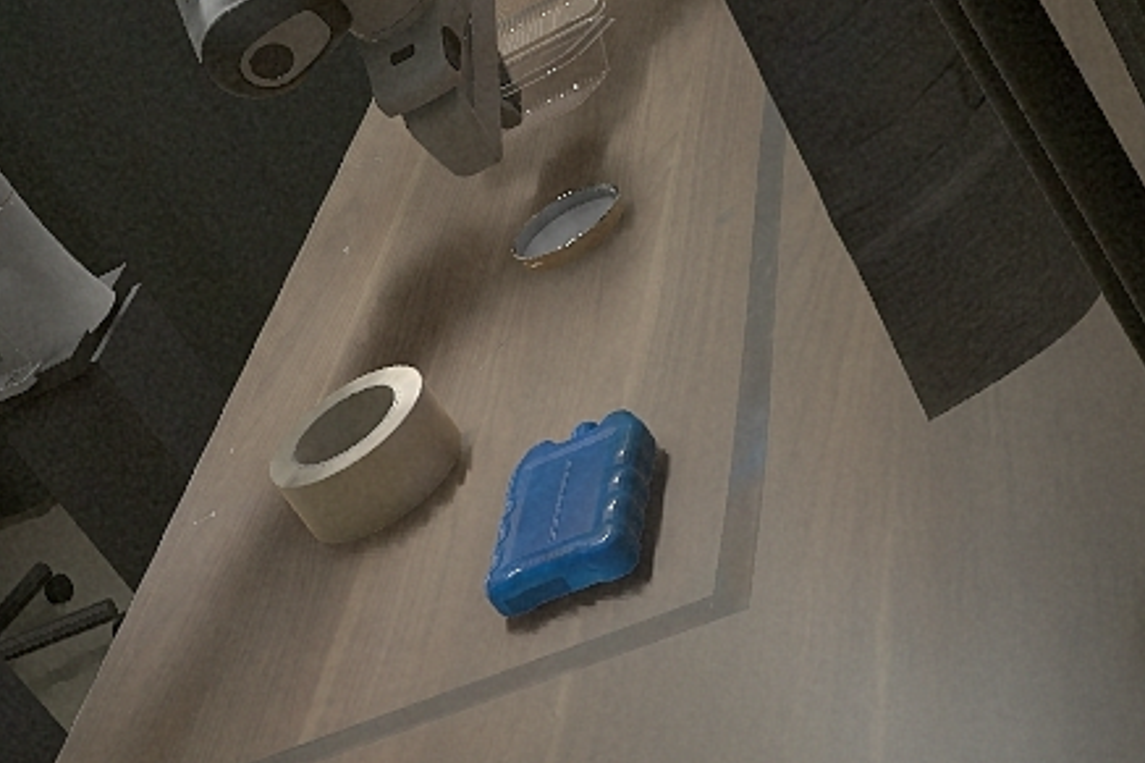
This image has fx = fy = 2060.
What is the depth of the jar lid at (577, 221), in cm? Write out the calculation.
True size ≈ 8.2 cm
Opposite edges: (521, 259), (617, 195)
Size in pixels = √((617 − 521)² + (259 − 195)²) = 115 px
Distance = focal length × true size ÷ size in pixels = 2060 × 8.2 ÷ 115 = 146.9 cm
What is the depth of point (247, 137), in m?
3.634
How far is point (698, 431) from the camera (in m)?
1.151
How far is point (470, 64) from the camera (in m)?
1.535
